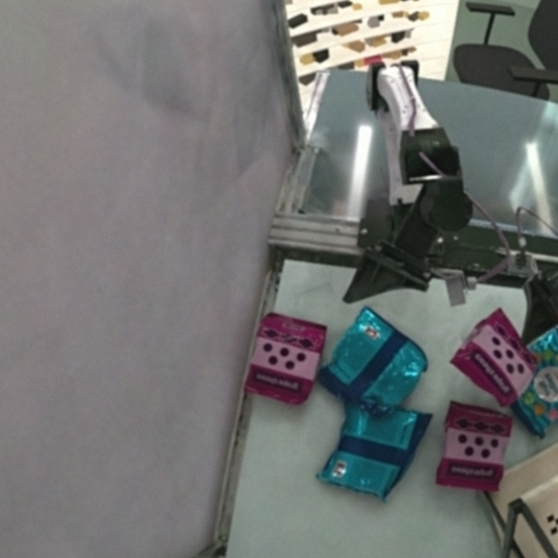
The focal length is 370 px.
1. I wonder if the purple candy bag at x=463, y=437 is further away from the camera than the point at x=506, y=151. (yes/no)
No
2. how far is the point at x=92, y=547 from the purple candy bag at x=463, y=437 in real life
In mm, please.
614 mm
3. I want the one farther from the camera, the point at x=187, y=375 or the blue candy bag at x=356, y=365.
The blue candy bag at x=356, y=365
